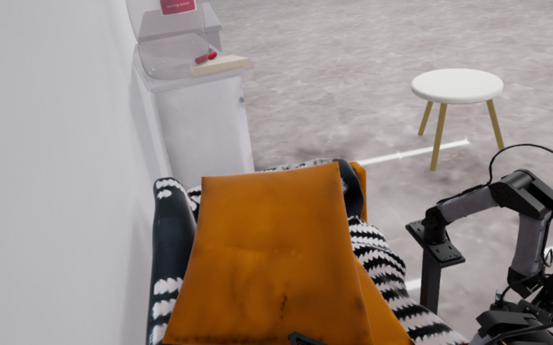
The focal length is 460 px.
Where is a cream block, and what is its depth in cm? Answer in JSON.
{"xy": [231, 64], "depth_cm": 176.8}
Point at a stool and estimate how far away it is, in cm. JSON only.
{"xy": [487, 84], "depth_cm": 234.1}
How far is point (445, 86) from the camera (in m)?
2.38
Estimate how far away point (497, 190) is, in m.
1.09
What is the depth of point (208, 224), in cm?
104.4
